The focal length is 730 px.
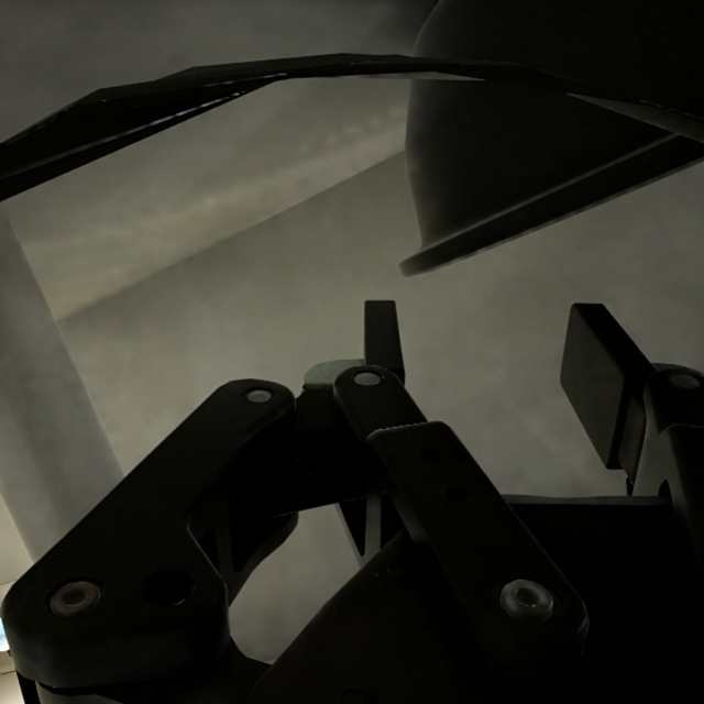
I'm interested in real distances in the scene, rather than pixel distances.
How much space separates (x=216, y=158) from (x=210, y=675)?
0.543 ft

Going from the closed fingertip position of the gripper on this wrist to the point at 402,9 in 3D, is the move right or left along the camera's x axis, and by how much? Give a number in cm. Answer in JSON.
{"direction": "left", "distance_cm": 1.9}

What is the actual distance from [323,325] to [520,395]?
10.5cm

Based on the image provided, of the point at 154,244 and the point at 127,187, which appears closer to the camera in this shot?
the point at 127,187

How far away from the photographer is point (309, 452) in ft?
0.40

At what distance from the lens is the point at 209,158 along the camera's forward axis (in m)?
0.21

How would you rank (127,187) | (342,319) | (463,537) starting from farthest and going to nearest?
(342,319) → (127,187) → (463,537)

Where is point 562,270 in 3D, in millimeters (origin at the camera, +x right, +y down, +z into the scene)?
(96, -37, 331)

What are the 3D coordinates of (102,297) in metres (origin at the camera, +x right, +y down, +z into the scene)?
(-0.139, -0.030, 0.406)

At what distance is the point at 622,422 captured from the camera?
138mm

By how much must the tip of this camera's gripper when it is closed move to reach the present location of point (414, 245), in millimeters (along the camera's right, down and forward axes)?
(0, -48, 178)

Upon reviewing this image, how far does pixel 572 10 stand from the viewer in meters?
0.12

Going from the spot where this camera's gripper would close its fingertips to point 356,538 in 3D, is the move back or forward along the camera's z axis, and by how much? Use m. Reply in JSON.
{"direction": "back", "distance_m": 0.051}

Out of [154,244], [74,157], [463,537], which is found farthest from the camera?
[154,244]

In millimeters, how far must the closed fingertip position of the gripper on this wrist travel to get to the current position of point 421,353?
190

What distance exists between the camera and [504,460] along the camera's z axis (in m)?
0.36

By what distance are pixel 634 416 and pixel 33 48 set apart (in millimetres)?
117

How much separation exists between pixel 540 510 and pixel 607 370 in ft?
0.18

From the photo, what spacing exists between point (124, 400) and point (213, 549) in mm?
346

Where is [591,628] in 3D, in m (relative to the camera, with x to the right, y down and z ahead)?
(0.026, 0.030, 0.080)

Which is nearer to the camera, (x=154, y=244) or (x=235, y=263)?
(x=154, y=244)

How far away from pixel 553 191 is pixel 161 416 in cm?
34.5

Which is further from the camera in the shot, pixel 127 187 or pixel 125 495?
pixel 127 187

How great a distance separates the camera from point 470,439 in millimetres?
365

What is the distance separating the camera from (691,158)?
4.11 inches

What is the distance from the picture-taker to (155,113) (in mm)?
64

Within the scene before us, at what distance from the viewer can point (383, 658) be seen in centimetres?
7.6
